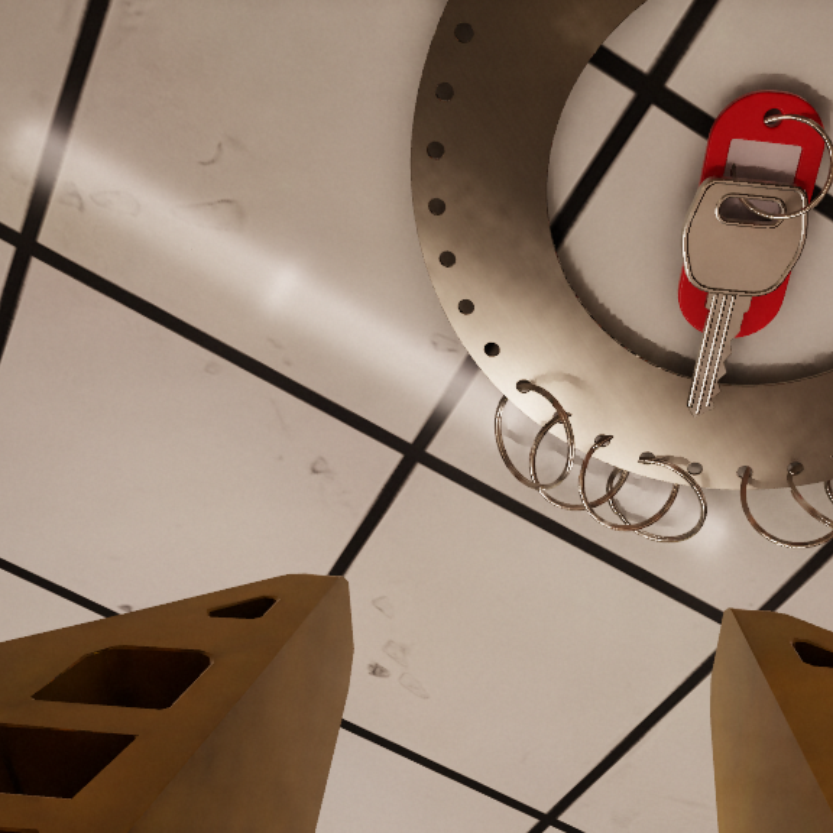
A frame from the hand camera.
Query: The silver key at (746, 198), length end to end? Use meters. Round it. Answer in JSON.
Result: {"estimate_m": 0.07}
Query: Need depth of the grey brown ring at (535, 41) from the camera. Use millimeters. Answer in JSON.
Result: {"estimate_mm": 167}
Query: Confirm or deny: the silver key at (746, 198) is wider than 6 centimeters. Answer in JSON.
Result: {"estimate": false}
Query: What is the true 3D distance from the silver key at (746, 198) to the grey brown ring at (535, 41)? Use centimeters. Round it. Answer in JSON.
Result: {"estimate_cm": 5}
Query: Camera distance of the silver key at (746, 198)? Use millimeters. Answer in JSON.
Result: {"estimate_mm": 175}
